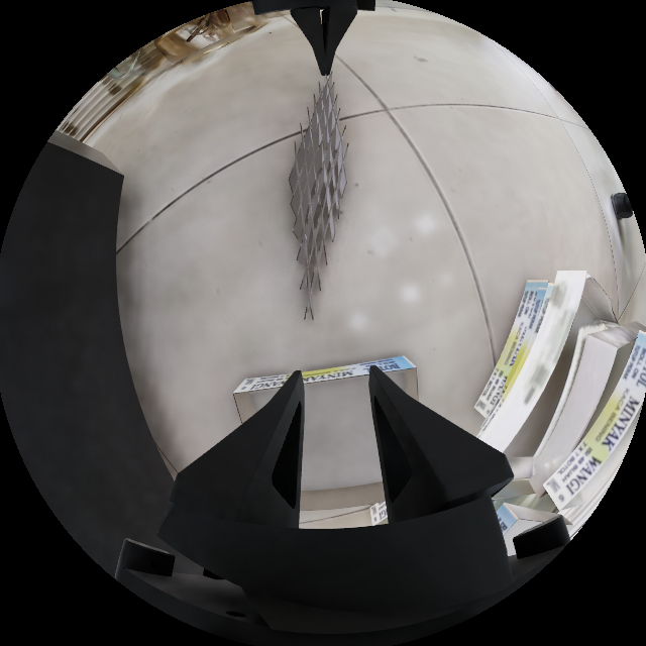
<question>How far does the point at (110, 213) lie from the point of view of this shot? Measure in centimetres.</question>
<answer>About 11.7 centimetres.</answer>
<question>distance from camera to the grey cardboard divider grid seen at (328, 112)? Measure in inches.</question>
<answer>Roughly 5.6 inches from the viewpoint.</answer>
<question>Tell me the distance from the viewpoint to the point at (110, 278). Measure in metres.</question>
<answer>About 0.129 metres.</answer>
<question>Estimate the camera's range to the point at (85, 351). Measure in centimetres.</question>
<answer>10.0 centimetres or so.</answer>
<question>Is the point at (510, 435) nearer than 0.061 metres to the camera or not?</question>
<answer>Nope.</answer>
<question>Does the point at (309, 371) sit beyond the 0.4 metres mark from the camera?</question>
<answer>Nope.</answer>
